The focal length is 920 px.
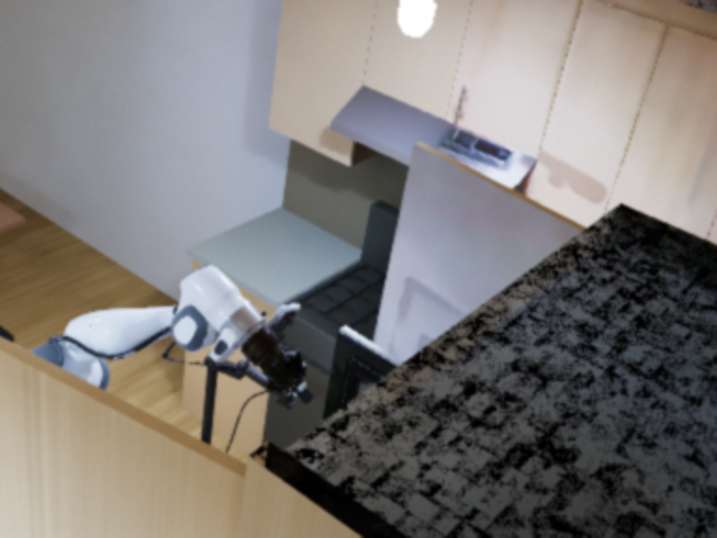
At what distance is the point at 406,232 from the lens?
1776 mm

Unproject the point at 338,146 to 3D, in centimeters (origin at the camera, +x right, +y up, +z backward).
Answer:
(-7.8, 49.0, -367.3)

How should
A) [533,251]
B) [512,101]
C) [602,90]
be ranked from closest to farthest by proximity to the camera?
[533,251] → [602,90] → [512,101]

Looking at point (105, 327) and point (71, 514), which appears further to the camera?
point (105, 327)

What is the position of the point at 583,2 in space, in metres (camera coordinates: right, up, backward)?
(0.702, 0.830, -2.864)

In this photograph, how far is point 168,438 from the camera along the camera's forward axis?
3.131ft

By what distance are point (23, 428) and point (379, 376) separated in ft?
2.465

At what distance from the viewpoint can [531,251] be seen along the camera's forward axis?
1.585 meters

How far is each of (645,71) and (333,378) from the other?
1.623 meters

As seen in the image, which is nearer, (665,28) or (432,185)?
(432,185)

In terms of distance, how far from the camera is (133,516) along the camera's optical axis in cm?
104.3

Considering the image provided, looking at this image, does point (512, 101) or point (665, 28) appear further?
point (512, 101)

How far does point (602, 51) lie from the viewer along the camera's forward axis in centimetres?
288.2

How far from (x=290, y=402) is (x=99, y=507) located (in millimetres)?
1089

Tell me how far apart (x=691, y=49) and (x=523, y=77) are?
0.562m

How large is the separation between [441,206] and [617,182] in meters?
1.490

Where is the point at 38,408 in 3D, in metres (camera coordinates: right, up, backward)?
(-0.365, -0.158, -1.043)

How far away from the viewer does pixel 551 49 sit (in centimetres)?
298.2

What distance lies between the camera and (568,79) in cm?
298.2

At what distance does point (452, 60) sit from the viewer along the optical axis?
3.219 meters

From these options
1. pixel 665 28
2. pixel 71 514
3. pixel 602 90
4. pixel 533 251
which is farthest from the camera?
pixel 602 90

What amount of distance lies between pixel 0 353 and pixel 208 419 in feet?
4.433

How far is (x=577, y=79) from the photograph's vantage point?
9.720ft
